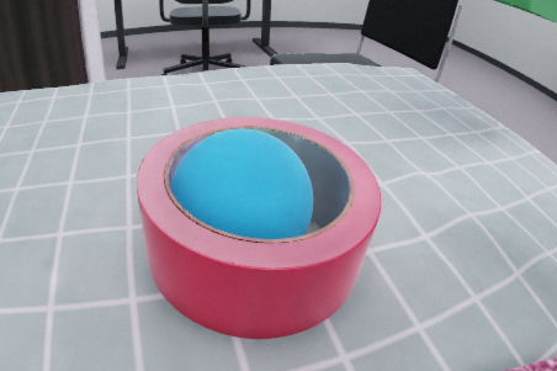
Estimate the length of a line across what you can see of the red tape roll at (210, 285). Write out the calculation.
Physical size ≈ 8.2 cm
Edge pixels: (142, 228), (374, 228)
Size in the image = 374 - 142 = 232 px
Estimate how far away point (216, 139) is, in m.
0.13
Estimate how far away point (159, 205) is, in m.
0.12
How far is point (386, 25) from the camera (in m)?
1.19
